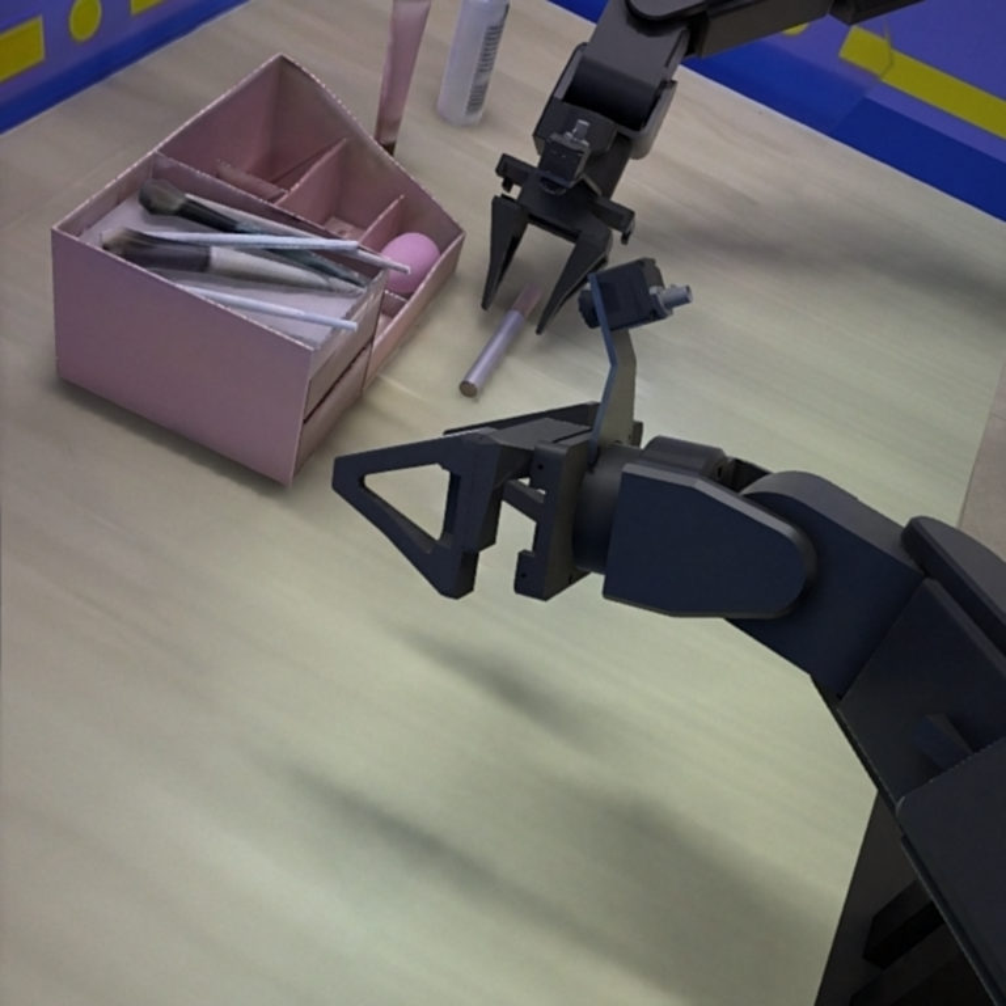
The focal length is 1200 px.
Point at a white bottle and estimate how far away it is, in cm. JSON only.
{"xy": [460, 92], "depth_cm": 102.3}
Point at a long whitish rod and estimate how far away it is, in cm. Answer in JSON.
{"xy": [244, 239], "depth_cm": 70.2}
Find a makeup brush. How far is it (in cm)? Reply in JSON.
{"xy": [176, 206], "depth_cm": 71.1}
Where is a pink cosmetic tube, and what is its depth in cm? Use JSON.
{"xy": [397, 92], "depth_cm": 93.1}
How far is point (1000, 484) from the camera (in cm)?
213.1
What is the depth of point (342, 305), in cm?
71.1
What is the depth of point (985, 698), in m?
0.379
